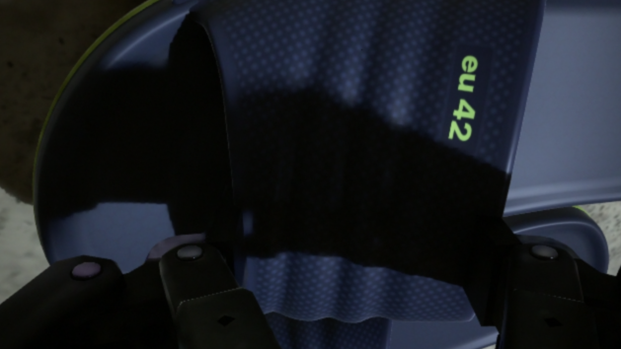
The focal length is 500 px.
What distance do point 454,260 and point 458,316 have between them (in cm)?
2.4

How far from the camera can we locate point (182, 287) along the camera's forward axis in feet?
0.283

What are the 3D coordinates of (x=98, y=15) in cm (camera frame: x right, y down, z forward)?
(-7.8, -5.9, 18.5)

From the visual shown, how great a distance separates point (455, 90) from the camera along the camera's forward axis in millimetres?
119

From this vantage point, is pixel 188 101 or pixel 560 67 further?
pixel 560 67

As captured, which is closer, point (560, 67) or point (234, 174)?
point (234, 174)

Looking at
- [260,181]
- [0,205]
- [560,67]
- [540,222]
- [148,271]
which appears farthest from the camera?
[540,222]

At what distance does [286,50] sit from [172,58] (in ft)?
0.124

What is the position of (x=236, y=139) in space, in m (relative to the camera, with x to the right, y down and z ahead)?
(-0.018, -0.008, 0.120)

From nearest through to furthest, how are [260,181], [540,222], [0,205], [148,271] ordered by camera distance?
[148,271]
[260,181]
[0,205]
[540,222]

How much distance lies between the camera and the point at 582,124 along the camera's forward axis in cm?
18.4

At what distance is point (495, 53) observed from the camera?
11.9 cm

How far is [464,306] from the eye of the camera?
0.135 meters

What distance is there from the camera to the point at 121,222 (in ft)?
0.518

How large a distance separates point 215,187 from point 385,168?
2.63 inches

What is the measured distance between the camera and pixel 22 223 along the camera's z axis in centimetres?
21.4

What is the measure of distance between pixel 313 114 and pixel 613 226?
27.4 cm

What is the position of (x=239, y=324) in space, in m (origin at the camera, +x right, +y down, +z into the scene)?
(-0.010, 0.021, 0.070)

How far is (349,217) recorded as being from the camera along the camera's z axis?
0.415ft

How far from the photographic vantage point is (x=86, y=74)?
130 millimetres

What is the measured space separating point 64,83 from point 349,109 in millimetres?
79

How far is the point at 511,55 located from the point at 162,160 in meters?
0.103
